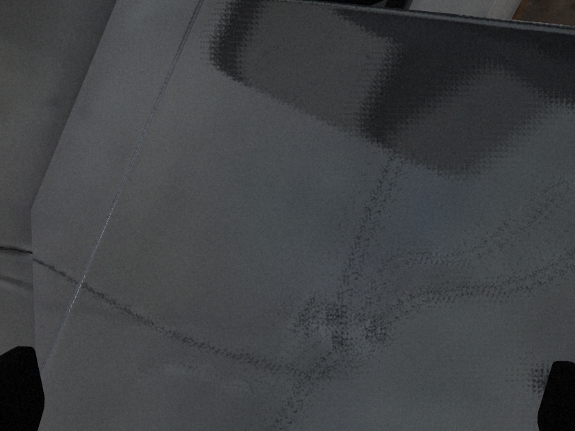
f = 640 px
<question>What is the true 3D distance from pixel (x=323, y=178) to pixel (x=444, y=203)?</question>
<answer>roughly 9.8 cm</answer>
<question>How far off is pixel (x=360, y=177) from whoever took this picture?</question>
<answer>roughly 31.1 cm</answer>
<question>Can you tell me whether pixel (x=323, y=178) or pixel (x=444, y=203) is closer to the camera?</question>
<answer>pixel (x=444, y=203)</answer>
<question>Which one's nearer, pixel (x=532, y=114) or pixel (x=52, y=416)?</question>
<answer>pixel (x=532, y=114)</answer>
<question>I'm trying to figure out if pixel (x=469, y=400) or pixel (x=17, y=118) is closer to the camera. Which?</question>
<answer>pixel (x=469, y=400)</answer>
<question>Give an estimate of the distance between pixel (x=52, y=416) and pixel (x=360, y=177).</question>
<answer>roughly 48.5 cm</answer>
